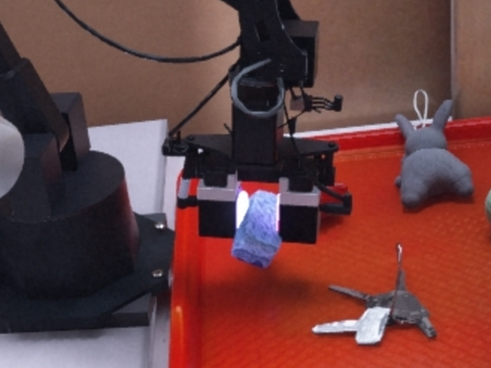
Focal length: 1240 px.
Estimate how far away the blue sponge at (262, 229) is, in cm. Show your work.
Real size ≈ 2.7 cm
Opposite edges: (241, 221), (278, 235)
Size in the image = √((278 − 241)² + (235 − 221)²) = 40 px
Distance from the camera = focal length × real size / size in the image = 1240 × 2.7 / 40 = 83.7 cm
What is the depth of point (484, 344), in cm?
77.9
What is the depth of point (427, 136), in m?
0.97
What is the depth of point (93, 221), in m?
0.85
